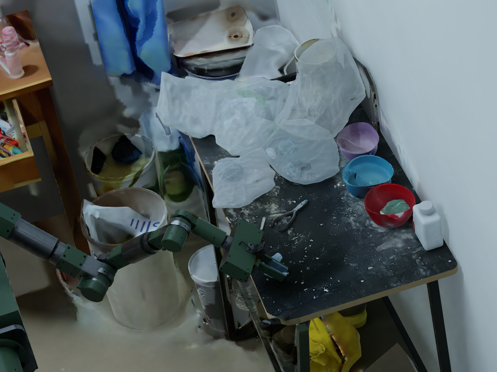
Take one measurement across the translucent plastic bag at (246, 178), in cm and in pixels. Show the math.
Physical size ≈ 17.2 cm
Edges: (213, 188), (274, 170)
Size in pixels = √((274 - 213)² + (188 - 170)²) = 64 px
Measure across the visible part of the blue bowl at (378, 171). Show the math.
Physical size ≈ 12.9 cm
Edges: (346, 186), (387, 161)
Size in pixels = √((387 - 346)² + (186 - 161)²) = 48 px
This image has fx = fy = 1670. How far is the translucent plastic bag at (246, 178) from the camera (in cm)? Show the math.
Distance = focal length · physical size / size in pixels = 1670 · 17.2 / 64 = 448.8 cm
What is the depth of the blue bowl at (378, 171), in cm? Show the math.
Distance = focal length · physical size / size in pixels = 1670 · 12.9 / 48 = 448.8 cm
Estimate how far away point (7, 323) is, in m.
3.882
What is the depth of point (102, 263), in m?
4.310
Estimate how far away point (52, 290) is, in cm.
566.7
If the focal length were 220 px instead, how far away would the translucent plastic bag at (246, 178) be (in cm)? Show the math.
Distance = focal length · physical size / size in pixels = 220 · 17.2 / 64 = 59.1 cm
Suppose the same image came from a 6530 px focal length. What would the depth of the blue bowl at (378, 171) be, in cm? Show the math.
Distance = focal length · physical size / size in pixels = 6530 · 12.9 / 48 = 1754.9 cm
